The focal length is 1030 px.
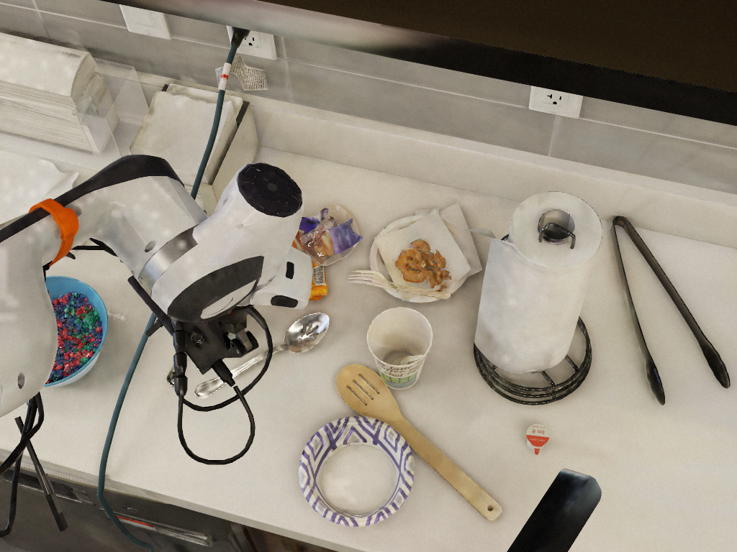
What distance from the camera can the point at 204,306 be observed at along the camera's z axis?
1000 mm

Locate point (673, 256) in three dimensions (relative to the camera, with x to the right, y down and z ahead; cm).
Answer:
(45.7, -2.9, 154.3)

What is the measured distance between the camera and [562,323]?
4.258ft

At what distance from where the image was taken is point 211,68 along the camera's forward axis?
1568 mm

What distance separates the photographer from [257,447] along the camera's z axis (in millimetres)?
1418

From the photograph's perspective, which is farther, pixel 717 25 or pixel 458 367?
pixel 458 367

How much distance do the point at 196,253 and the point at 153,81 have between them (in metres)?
0.712

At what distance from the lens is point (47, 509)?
1695mm

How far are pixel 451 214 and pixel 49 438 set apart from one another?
26.46 inches

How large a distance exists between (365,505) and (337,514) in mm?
55

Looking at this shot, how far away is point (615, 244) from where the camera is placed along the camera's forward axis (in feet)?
5.043

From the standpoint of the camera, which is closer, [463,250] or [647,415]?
[647,415]

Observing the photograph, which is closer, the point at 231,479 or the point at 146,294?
the point at 146,294

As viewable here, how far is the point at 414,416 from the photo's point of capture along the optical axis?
4.697ft

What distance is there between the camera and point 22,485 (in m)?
1.530

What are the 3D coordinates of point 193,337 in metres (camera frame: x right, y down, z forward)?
(-0.187, 0.066, 1.103)

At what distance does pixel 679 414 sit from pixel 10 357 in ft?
3.086

